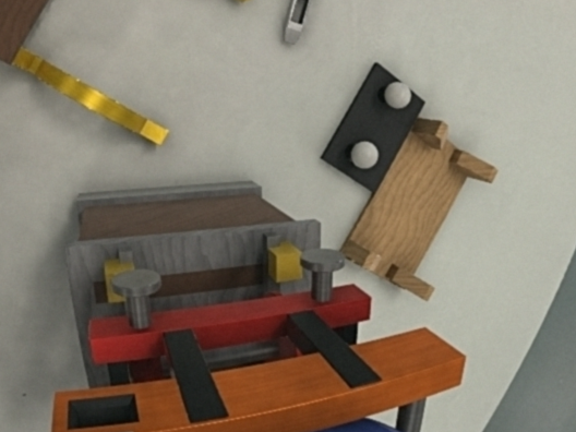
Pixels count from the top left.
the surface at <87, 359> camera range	0.191 meters
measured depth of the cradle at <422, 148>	0.352 meters
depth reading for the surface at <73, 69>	0.255 meters
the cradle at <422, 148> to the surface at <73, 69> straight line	0.253 meters
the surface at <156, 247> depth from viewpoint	0.191 meters
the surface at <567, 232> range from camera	0.458 meters
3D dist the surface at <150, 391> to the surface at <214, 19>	0.239 meters
